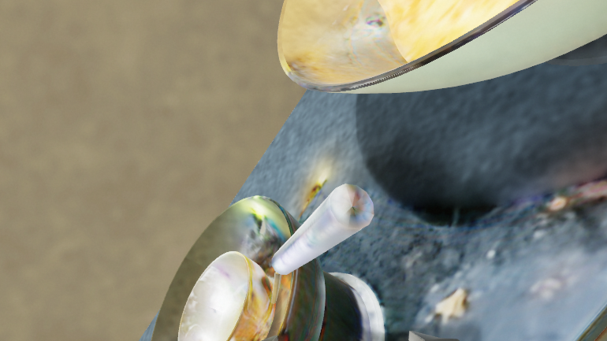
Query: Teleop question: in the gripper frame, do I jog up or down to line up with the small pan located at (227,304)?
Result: Down.
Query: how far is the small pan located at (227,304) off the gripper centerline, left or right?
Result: Left: 0.101 metres.
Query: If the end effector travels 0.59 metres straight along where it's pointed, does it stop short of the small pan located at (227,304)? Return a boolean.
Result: False
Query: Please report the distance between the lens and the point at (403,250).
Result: 0.506 metres.
